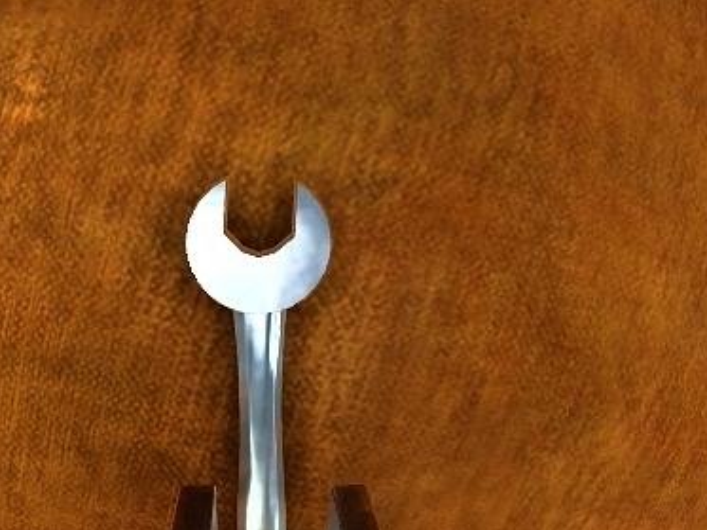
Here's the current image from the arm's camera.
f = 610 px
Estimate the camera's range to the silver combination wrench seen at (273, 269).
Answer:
116 millimetres
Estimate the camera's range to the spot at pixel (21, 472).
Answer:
123 millimetres
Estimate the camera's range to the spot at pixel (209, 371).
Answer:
124 millimetres
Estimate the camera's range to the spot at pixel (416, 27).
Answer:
116 millimetres
